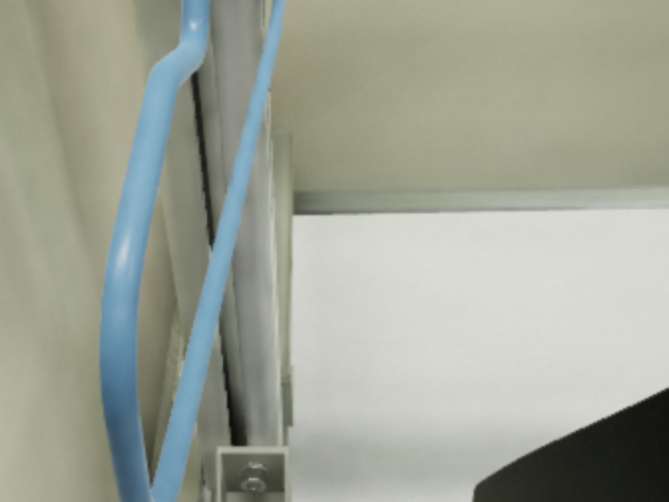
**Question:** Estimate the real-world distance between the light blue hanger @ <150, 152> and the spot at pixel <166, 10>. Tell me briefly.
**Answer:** Straight-line distance, the light blue hanger @ <150, 152> to the spot at pixel <166, 10>: 0.198 m.

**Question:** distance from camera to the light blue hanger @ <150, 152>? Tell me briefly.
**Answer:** Along the camera's viewing axis, the light blue hanger @ <150, 152> is 0.104 m out.

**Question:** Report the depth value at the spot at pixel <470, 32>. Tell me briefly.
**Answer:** The spot at pixel <470, 32> has a depth from the camera of 0.685 m.

